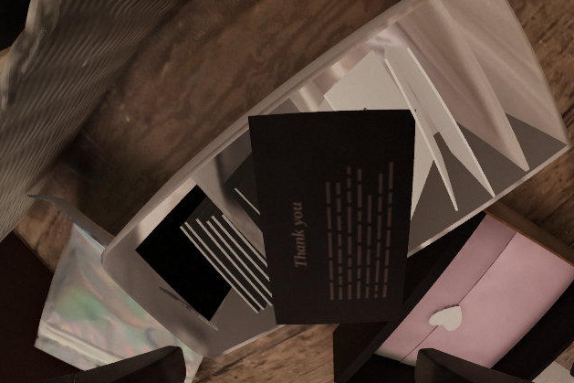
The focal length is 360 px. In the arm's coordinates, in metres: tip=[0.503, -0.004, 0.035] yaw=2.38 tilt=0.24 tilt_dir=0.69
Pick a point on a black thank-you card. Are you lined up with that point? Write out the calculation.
Black thank-you card: at (330, 240)
Where the gripper would land: (305, 266)
Gap right in the picture ≈ 0.009 m
Gap up in the picture ≈ 0.012 m
Picture right, in the arm's axes = (cos(yaw), sin(yaw)) = (cos(2.38), sin(2.38)) = (-0.724, 0.690)
Picture up, in the arm's axes = (-sin(yaw), cos(yaw)) = (-0.690, -0.724)
Move = gap right × picture right + gap up × picture up = 0.009 × (-0.724, 0.690) + 0.012 × (-0.690, -0.724) = (-0.015, -0.002) m
Goal = tip + move = (0.503, -0.004) + (-0.015, -0.002) = (0.488, -0.006) m
Length of the move = √((-0.015)² + (-0.002)²) = 0.015 m
Lined up (within 0.02 m)? 0.015 < 0.02, so yes
